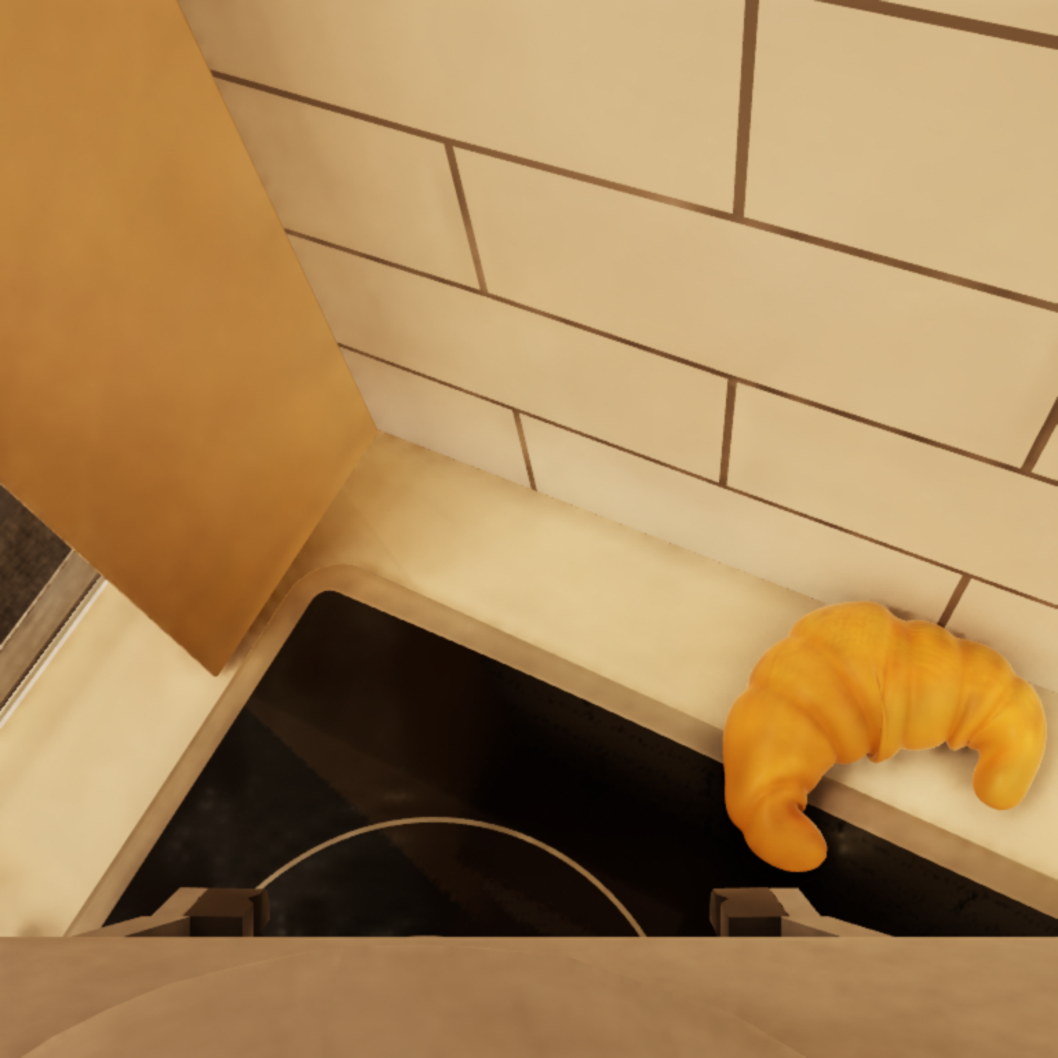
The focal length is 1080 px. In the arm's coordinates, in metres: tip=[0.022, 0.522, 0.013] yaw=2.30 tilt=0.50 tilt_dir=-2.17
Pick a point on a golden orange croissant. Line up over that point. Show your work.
Golden orange croissant: pixel (801, 699)
Spot straight below the gripper: (514, 952)
Gap right in the image ≈ 0.060 m
Gap up in the image ≈ 0.043 m
Image right, in the arm's axes = (cos(yaw), sin(yaw)) = (cos(2.30), sin(2.30)) = (-0.666, 0.746)
Image up, in the arm's axes = (-sin(yaw), cos(yaw)) = (-0.746, -0.666)
Move = gap right · image right + gap up · image up = 0.060 · (-0.666, 0.746) + 0.043 · (-0.746, -0.666) = (-0.072, 0.016) m
New position = tip + move = (0.022, 0.522) + (-0.072, 0.016) = (-0.050, 0.538) m
Distance to move = √((-0.072)² + 0.016²) = 0.074 m
Lined up to begin with (within 0.02 m)? 0.074 ≥ 0.02, so no
